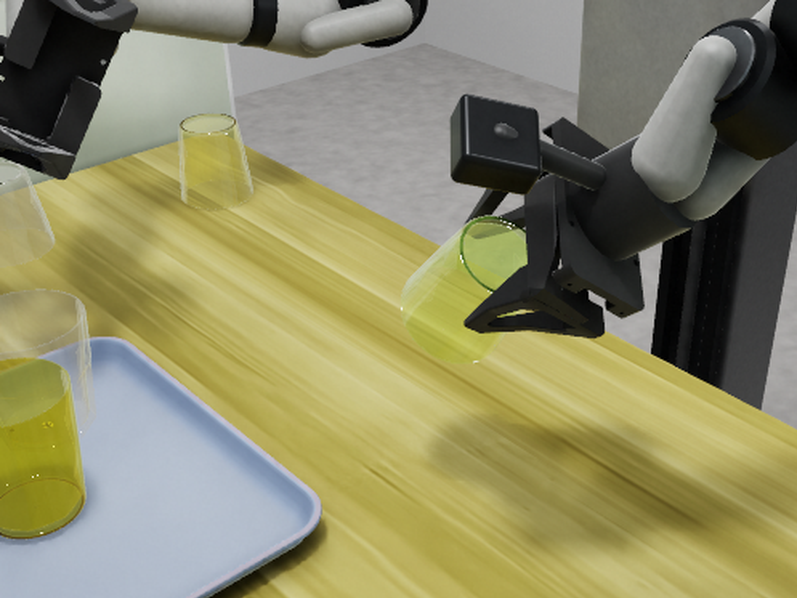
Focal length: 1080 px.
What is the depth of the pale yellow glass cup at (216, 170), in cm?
110.3
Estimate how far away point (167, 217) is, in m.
1.06
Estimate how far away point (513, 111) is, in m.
0.54
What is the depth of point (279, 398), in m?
0.81
